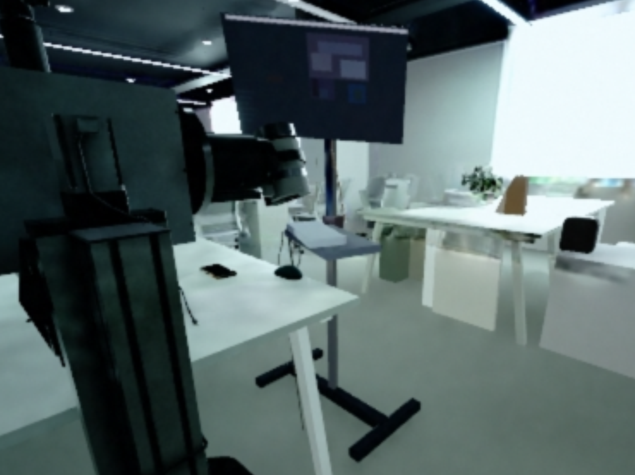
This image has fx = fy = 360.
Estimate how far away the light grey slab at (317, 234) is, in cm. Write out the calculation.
True size ≈ 16.4 cm
Endpoints: (293, 234), (341, 234)
Size in the image = 341 − 293 = 48 px
Depth = focal length × true size / size in the image = 360 × 16.4 / 48 = 123.0 cm
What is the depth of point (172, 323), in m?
0.435
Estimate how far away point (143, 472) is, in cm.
44.5
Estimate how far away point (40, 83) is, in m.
0.455
